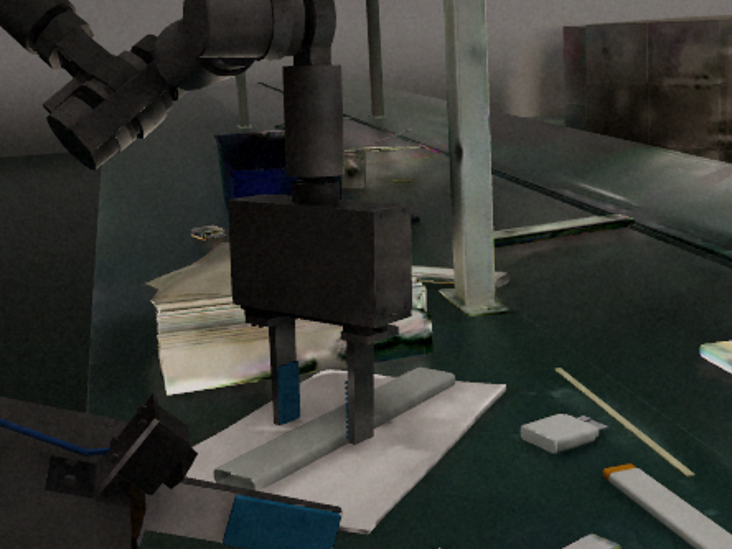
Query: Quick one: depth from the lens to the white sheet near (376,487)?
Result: 75.3 centimetres
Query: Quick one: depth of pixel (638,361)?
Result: 99.8 centimetres
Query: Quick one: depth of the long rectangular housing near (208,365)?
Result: 97.0 centimetres
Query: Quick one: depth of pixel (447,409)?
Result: 88.6 centimetres
